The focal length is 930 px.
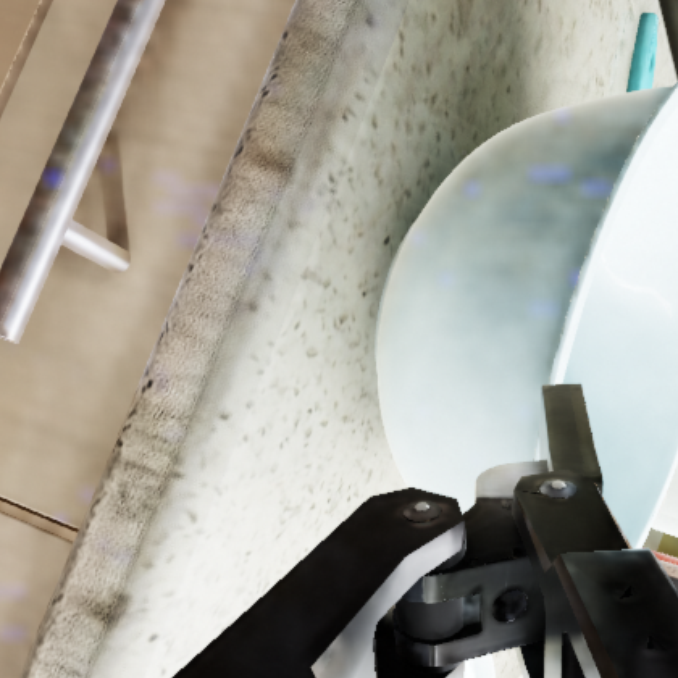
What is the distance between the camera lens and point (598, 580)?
0.096m

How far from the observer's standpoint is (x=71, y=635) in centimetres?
24.5

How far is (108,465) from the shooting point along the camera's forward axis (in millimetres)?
257

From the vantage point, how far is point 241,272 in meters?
0.255

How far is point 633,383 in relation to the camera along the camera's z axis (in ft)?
1.203

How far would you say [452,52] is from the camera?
0.298m

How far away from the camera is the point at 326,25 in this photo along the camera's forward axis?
0.266 metres
